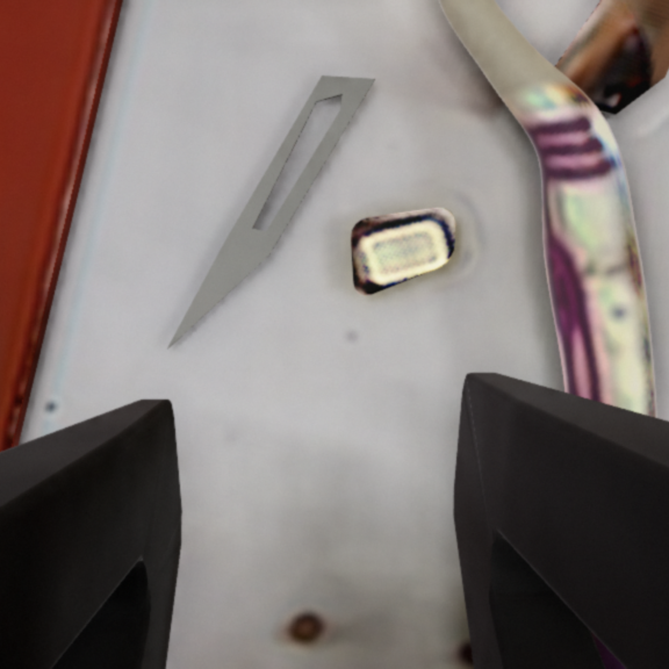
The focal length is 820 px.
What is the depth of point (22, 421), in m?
0.107
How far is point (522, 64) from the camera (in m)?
0.090
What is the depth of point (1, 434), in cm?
10.5
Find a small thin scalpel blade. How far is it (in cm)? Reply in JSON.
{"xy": [246, 252], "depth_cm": 10.3}
